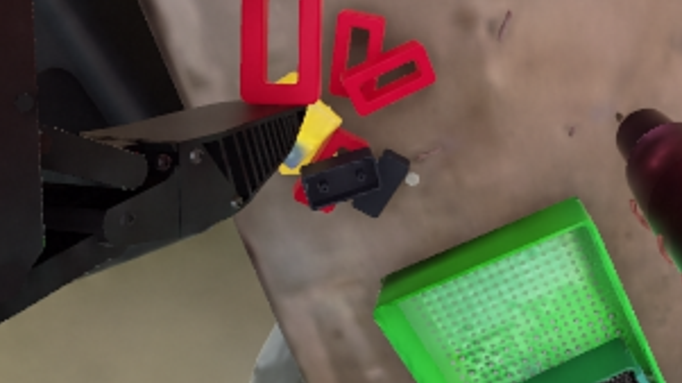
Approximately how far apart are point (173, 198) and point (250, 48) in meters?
0.066

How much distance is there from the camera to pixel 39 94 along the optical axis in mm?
813

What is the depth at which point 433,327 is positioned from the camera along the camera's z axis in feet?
1.219

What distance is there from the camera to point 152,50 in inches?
37.60

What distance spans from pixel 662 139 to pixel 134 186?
0.144m

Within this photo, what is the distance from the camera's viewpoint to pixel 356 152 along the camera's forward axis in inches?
12.05

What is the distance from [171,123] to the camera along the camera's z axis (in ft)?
0.521

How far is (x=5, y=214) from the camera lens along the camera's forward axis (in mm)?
86

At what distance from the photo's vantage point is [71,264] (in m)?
0.118

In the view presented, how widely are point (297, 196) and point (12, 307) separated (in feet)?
0.702

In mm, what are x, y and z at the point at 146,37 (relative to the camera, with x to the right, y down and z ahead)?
(-290, -255, 950)

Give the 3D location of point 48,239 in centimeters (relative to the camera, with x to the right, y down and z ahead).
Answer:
(-5.0, 0.7, 12.1)

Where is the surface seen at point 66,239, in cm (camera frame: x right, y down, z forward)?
(-4.7, 0.7, 12.0)

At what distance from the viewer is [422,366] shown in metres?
0.368

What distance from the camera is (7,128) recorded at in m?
0.084
